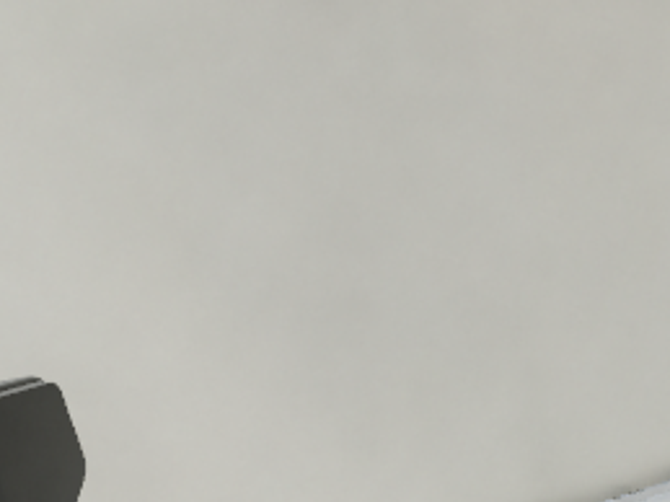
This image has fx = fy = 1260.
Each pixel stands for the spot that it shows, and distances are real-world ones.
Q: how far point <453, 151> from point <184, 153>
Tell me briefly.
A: Around 43 mm, point to point.
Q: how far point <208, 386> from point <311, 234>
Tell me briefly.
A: Around 32 mm, point to point.
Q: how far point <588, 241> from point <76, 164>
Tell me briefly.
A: Around 86 mm, point to point.
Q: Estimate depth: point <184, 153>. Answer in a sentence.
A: Its depth is about 201 mm.
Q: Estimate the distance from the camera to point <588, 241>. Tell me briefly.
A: Close to 219 mm.
